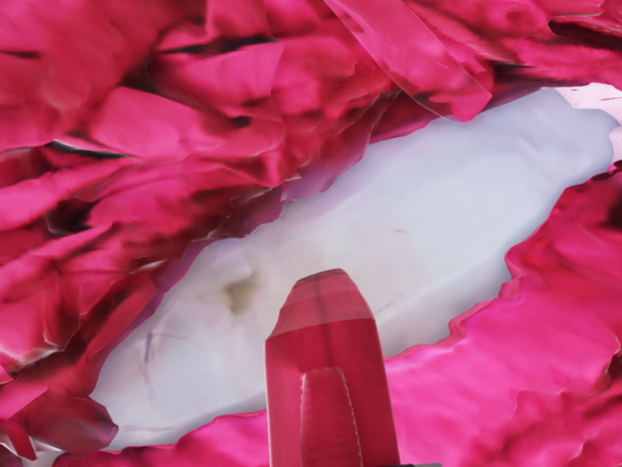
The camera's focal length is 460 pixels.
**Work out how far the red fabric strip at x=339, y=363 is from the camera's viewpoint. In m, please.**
approx. 0.09m

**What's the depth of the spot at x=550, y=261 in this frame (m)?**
approx. 0.24m

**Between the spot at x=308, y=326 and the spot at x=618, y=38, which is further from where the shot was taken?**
the spot at x=618, y=38

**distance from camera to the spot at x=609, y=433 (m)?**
approx. 0.20m

